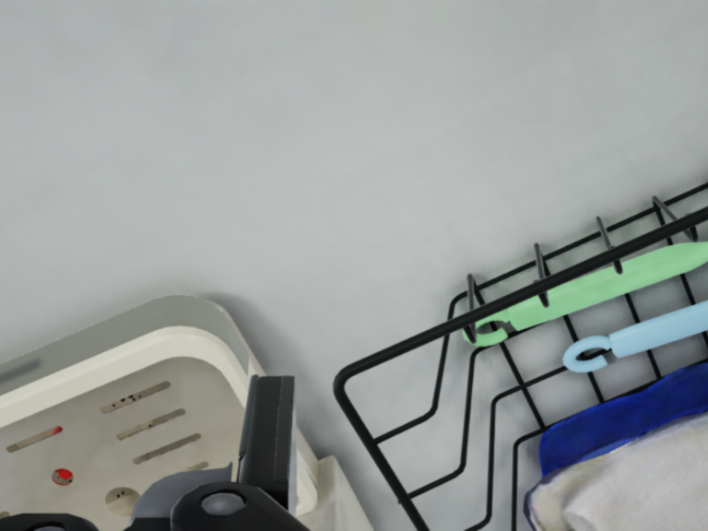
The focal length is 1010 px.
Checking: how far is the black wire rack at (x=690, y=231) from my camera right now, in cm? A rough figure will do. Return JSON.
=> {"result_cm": 36}
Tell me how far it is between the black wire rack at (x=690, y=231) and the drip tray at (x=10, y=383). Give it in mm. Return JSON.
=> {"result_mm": 274}
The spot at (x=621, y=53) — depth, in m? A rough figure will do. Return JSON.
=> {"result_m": 0.41}
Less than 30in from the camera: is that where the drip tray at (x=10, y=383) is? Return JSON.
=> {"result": true}
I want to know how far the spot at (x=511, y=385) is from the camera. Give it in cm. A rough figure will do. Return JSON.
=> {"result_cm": 48}
